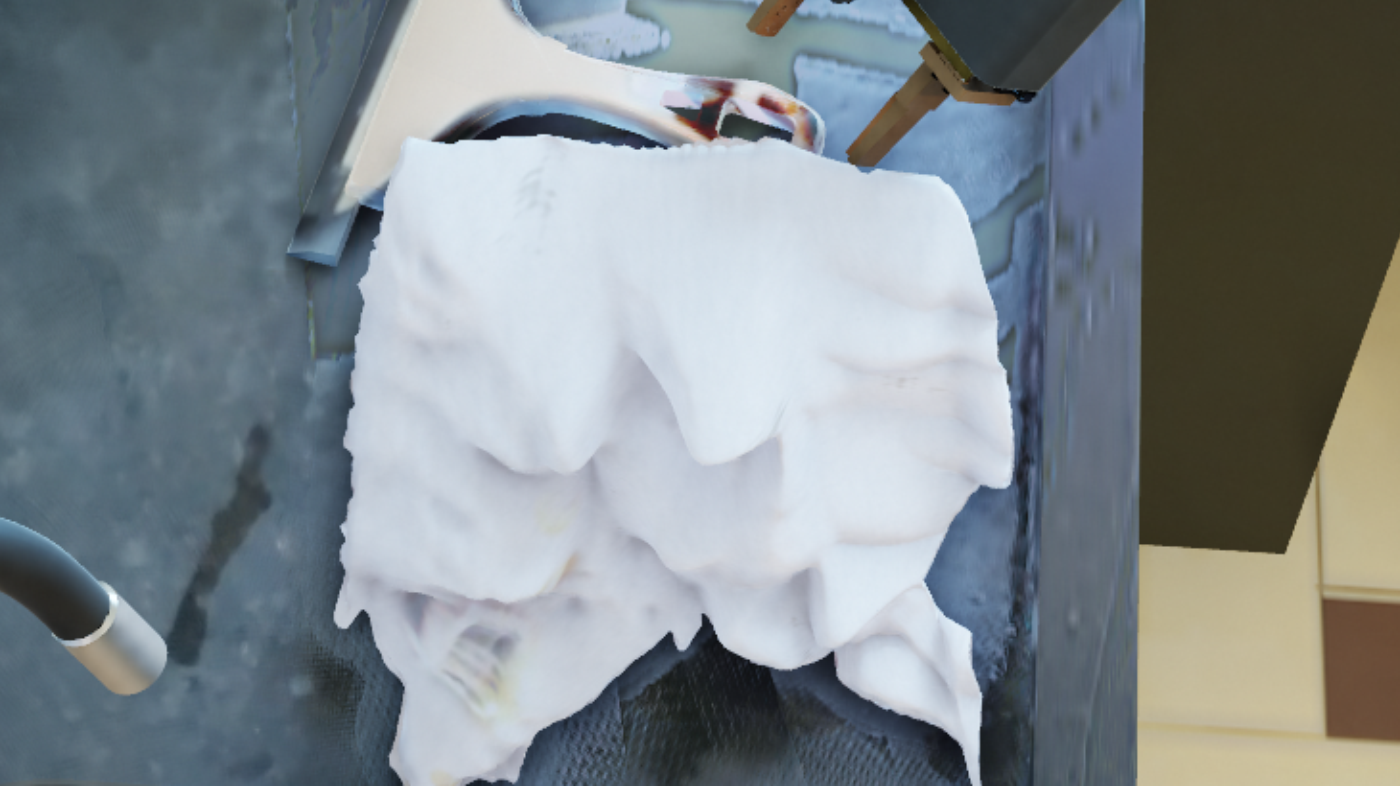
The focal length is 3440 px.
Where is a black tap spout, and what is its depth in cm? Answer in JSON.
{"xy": [100, 618], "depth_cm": 108.4}
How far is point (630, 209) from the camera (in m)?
1.306
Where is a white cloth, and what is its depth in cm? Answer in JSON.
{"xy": [804, 340], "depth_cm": 126.9}
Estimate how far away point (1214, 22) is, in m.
1.807
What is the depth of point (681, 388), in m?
1.225
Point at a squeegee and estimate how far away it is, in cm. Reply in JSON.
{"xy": [436, 25], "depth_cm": 138.2}
